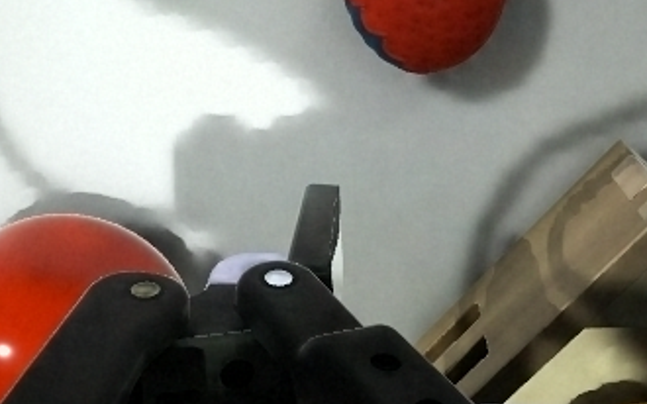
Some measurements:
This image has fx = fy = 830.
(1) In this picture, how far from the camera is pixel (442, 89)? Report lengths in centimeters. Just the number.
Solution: 24.9
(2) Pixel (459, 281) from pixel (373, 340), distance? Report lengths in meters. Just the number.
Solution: 0.179
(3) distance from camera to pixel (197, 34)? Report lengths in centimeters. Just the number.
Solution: 24.8
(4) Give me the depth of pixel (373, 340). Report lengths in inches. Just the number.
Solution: 3.9
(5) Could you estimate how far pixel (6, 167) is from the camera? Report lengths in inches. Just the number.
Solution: 10.6
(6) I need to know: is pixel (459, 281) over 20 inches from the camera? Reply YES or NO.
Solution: NO
